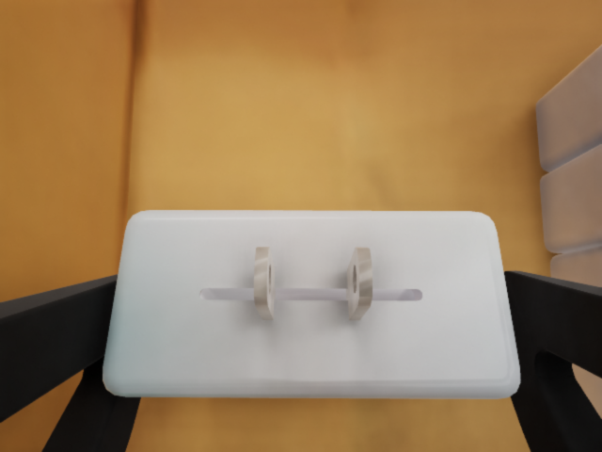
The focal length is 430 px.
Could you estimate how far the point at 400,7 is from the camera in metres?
0.135

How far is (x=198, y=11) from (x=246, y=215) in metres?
0.101

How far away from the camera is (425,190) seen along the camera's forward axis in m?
0.124

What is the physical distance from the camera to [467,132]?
0.418 ft

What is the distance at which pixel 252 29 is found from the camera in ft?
0.438

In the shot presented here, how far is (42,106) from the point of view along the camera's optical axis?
0.083 metres

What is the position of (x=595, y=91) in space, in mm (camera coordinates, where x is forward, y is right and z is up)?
(102, 69, 32)

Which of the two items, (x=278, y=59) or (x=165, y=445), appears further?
(x=278, y=59)

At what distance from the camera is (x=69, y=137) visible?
0.301 ft

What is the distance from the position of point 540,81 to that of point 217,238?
0.118 metres

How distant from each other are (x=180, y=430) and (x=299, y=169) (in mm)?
77

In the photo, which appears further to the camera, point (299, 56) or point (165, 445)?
point (299, 56)

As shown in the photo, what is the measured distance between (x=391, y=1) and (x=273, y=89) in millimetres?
47

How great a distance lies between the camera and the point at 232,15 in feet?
0.441

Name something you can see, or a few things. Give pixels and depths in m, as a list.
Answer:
- white charger [392,291]: 0.103 m

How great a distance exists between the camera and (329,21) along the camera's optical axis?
0.440 ft

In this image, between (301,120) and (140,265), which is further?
(301,120)

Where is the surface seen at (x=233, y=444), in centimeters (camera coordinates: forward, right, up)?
(11.2, -1.7, -5.6)
